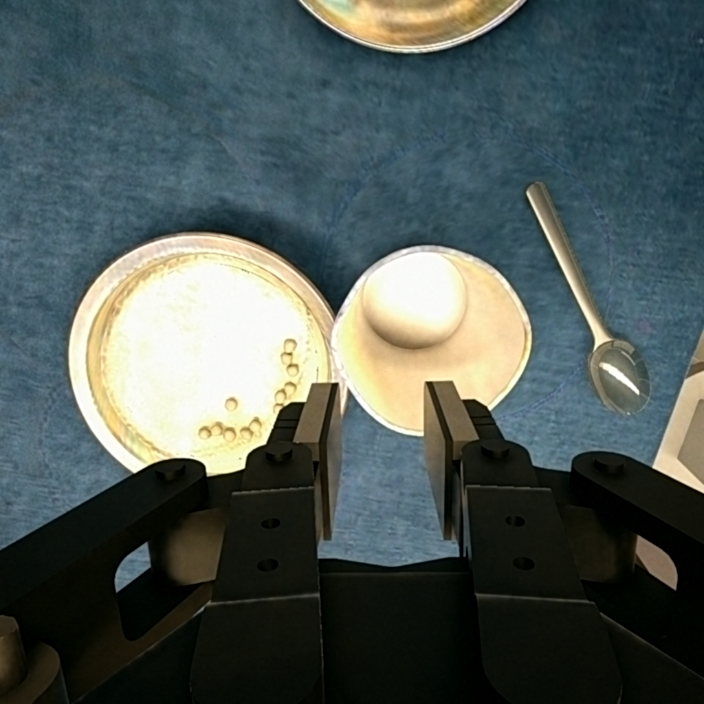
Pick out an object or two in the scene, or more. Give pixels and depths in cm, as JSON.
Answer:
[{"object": "metal bowl", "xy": [105, 311], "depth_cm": 30.2}, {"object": "white cup", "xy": [437, 331], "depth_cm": 32.7}, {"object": "metal spoon", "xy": [615, 378], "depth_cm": 33.7}]

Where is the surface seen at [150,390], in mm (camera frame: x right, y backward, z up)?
(-104, -324, -20)

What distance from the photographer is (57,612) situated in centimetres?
8.4

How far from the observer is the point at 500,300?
260 mm

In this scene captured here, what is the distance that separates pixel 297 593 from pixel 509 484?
0.148 ft

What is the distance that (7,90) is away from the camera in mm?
301

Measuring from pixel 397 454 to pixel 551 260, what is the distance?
0.438ft

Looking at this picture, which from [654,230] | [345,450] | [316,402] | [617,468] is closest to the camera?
[617,468]

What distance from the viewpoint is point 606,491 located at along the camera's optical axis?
99mm

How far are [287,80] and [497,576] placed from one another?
27.7 cm

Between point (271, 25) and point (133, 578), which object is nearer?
point (271, 25)

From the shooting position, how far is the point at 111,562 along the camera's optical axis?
91mm

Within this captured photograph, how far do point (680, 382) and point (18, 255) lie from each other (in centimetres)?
35.7

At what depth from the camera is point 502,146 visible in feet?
0.997

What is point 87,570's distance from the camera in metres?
0.088

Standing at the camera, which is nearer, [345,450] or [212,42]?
[212,42]

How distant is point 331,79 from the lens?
0.296 m

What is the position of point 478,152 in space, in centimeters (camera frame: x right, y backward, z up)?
(6.1, -30.5, 9.7)
